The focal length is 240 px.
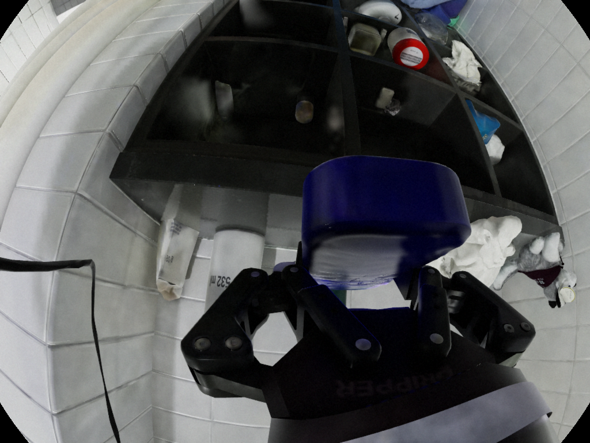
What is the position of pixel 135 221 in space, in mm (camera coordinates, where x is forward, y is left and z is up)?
(276, 217, 0)

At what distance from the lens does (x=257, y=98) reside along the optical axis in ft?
1.48

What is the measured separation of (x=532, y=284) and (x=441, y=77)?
0.53 meters

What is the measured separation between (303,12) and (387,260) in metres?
0.64

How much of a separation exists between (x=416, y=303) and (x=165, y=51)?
399 millimetres

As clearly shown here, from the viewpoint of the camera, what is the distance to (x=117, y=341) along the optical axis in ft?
0.73

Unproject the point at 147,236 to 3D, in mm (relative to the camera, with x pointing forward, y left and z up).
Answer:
(314, 223, -22)

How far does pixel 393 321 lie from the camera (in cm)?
8.1

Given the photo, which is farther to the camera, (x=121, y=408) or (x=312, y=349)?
(x=121, y=408)

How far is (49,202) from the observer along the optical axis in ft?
0.50

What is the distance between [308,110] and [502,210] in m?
0.37

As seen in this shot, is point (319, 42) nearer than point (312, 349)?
No

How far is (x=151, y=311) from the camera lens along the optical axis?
1.086 feet

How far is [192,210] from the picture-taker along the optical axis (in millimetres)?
281

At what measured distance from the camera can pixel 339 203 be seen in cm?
7.1

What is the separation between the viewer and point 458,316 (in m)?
0.10

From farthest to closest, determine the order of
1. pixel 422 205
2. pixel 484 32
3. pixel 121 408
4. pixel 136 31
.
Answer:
1. pixel 484 32
2. pixel 136 31
3. pixel 121 408
4. pixel 422 205
